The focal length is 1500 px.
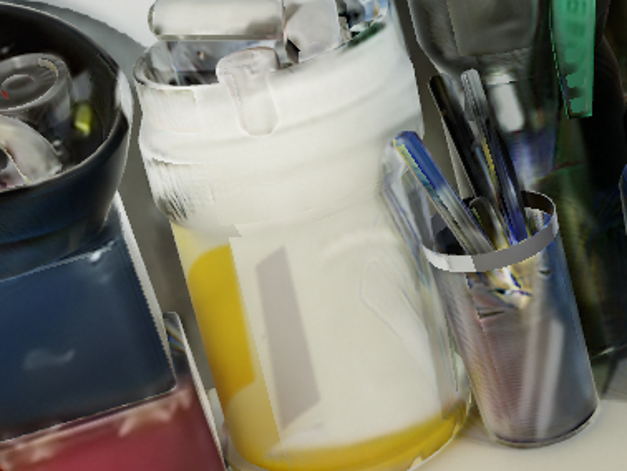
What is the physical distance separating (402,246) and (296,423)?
0.086m

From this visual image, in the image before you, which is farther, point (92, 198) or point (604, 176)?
point (604, 176)

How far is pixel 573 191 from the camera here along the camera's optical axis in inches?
24.76

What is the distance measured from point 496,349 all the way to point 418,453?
0.194ft

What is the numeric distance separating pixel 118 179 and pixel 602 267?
0.211 meters

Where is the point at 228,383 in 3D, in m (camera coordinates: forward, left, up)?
(0.630, 0.036, -0.062)

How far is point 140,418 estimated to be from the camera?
2.055 feet

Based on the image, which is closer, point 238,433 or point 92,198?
point 92,198

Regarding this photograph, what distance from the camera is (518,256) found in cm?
58.8

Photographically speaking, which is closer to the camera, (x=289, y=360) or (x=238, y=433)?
(x=289, y=360)

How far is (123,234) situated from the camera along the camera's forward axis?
1.997 feet

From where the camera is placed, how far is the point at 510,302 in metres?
0.593

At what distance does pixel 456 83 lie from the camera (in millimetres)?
629

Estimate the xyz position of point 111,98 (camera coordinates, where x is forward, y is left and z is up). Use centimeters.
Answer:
(60.6, 8.0, 5.4)

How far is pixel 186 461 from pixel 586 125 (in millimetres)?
220

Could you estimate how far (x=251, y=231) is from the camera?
58.1 centimetres

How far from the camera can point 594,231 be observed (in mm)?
638

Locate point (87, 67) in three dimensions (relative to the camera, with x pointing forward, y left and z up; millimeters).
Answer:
(619, 91, 68)

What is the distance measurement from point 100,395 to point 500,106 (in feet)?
0.666

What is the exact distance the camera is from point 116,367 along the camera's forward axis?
620mm

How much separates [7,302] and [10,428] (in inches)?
2.25
